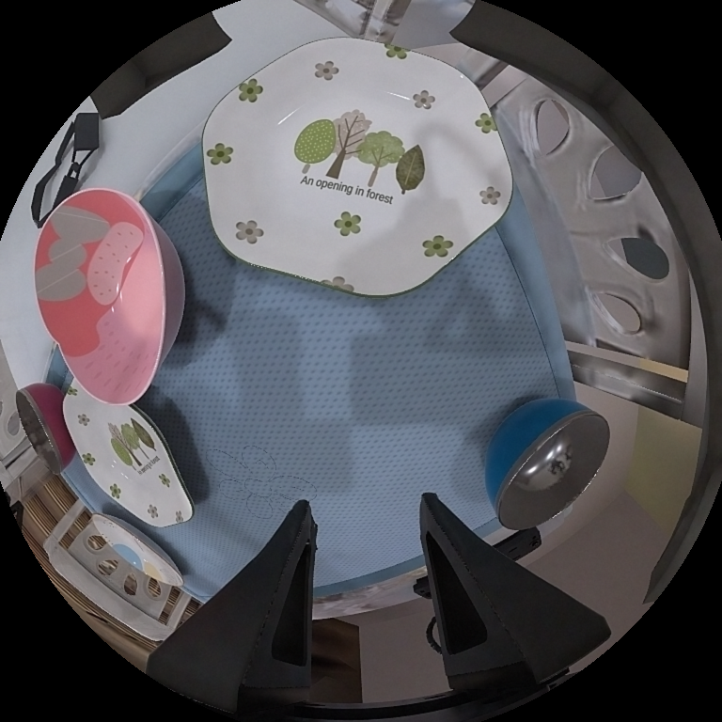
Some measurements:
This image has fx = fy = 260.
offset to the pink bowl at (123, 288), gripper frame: Left by 190 millimetres, up by 86 millimetres, forward by 104 millimetres
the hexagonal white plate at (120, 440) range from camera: 191 millimetres
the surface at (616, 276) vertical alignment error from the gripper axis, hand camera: Up by 100 millimetres
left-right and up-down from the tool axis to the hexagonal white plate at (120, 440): Left by 260 millimetres, down by 67 millimetres
